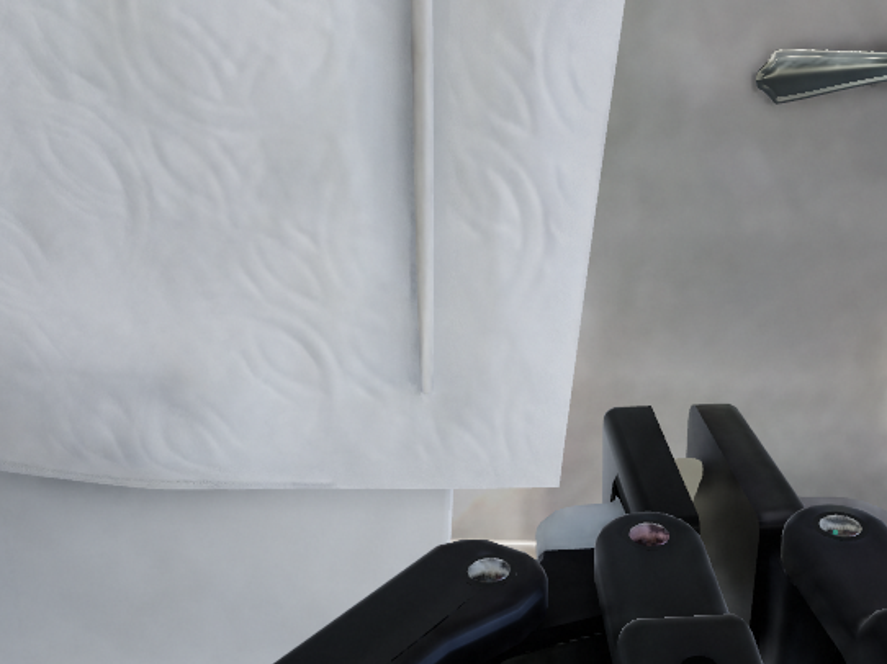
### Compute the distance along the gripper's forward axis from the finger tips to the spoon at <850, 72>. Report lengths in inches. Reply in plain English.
Along where the gripper points, the separation between its tips and the spoon at <850, 72> is 11.9 inches.

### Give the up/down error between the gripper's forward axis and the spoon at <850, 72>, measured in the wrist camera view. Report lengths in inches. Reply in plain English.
For the arm to point straight at the spoon at <850, 72>, its up/down shift in the gripper's own frame is 1.0 inches up.

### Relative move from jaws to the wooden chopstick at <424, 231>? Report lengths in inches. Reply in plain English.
The fingertips will meet the wooden chopstick at <424, 231> after a gripper-frame move of 1.4 inches left, 0.2 inches up and 5.3 inches forward.

